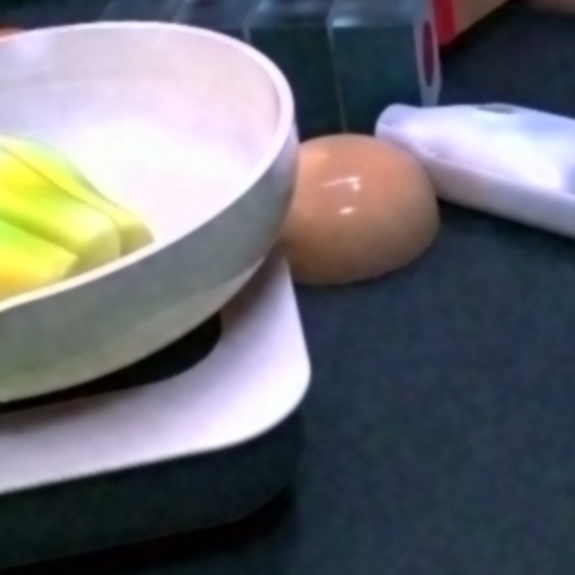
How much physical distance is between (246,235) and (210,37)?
0.07 meters

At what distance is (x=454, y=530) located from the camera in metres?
0.26

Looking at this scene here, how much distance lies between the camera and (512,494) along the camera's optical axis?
267 mm

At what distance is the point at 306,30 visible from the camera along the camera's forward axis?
0.37 m

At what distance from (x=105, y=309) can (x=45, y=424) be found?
3.1 cm

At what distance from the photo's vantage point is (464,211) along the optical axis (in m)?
0.35

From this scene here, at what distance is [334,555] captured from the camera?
0.26 meters

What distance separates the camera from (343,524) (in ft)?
0.88

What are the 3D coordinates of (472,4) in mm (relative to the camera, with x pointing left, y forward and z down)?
(-55, 413, -84)

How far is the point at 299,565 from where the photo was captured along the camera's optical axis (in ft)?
0.85

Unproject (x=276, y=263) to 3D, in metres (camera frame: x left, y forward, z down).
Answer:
(0.002, 0.283, -0.005)

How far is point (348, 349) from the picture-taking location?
1.024 feet

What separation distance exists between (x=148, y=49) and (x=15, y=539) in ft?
0.39

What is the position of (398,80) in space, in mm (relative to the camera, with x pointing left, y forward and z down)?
(-29, 373, -55)

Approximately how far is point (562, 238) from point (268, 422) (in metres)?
0.12

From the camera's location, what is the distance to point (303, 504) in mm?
273
